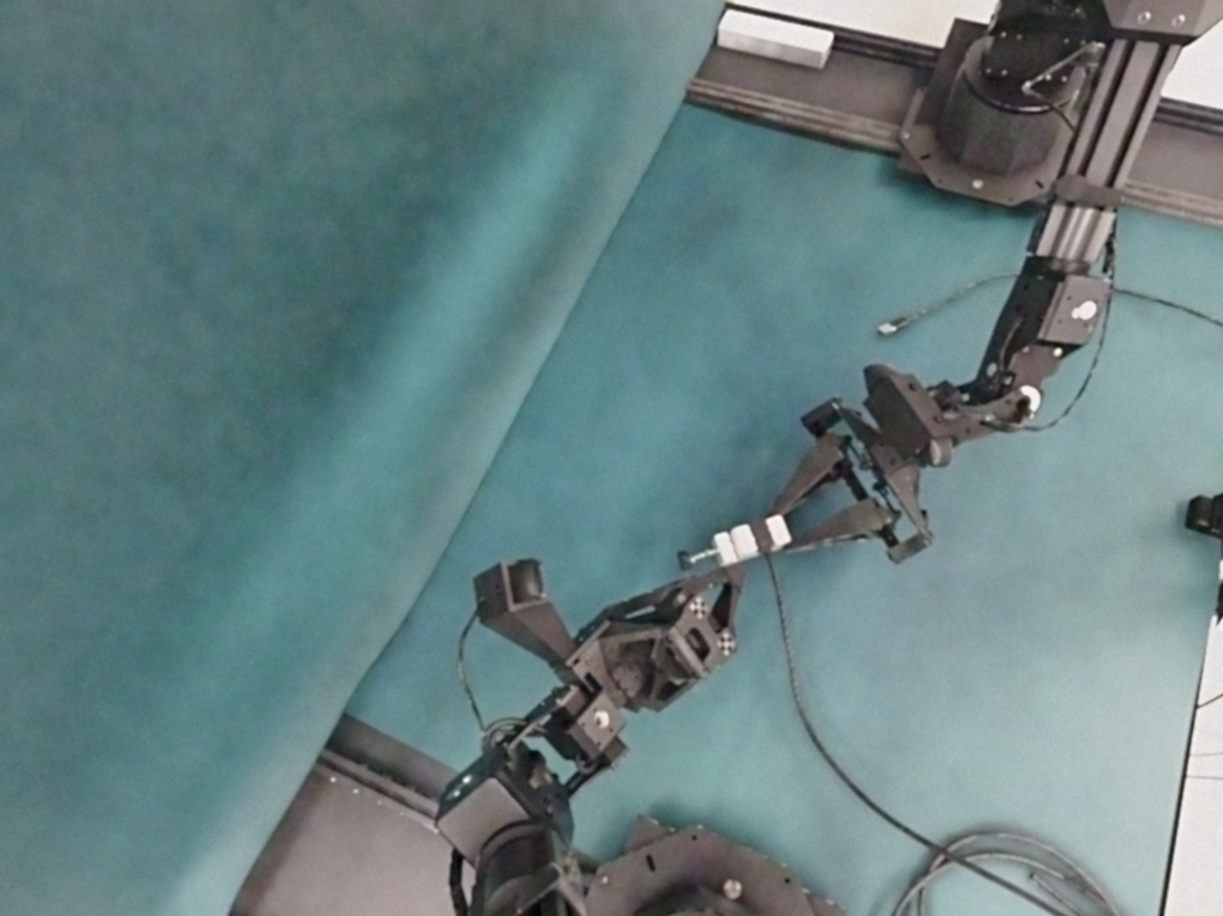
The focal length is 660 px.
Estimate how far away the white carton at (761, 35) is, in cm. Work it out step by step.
Physical size ≈ 14.8 cm
Opposite edges: (719, 26), (829, 51)
Size in the image = √((829 − 719)² + (51 − 26)²) = 113 px
Depth = focal length × physical size / size in the image = 660 × 14.8 / 113 = 86.4 cm
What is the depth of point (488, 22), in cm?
51.8
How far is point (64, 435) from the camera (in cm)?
33.5
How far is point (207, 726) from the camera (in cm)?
49.9
